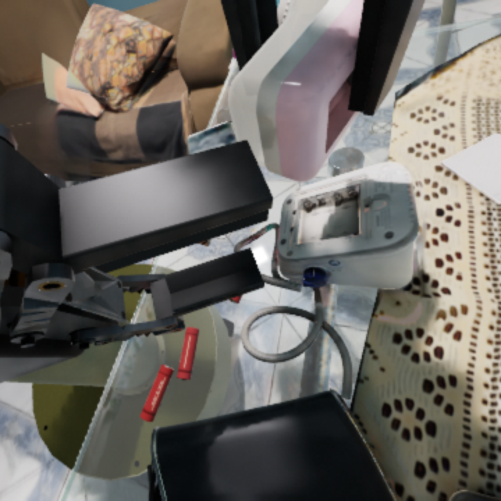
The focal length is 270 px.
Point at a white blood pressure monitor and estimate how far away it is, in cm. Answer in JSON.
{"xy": [377, 230], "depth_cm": 21.1}
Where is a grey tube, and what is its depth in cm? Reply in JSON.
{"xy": [316, 281], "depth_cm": 24.0}
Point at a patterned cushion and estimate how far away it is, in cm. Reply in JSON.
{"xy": [121, 54], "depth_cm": 114.9}
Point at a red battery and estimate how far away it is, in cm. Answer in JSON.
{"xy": [160, 386], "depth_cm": 26.0}
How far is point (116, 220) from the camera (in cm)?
7.1
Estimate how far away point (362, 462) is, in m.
0.18
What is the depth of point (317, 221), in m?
0.27
